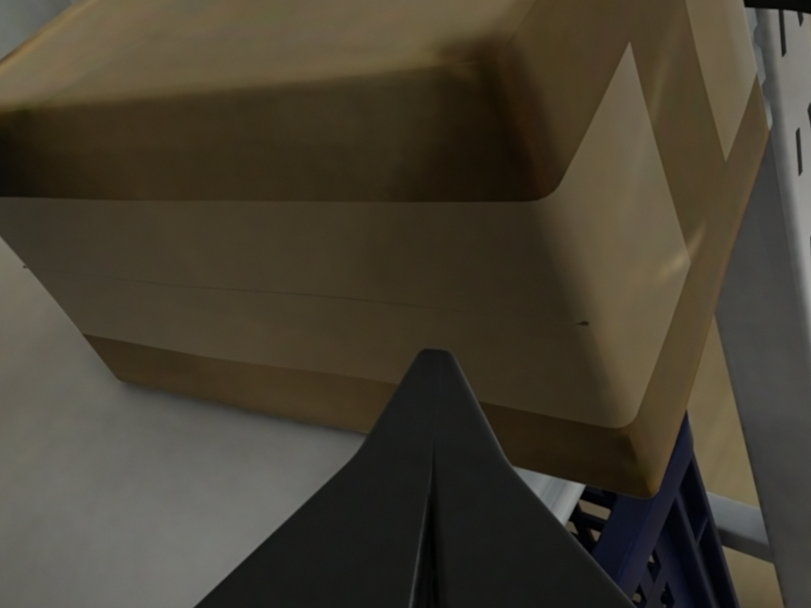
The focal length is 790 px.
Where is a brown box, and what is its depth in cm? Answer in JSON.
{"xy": [400, 97], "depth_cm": 9.4}
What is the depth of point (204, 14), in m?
0.147
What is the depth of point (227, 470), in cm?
17.2
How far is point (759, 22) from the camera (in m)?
0.252
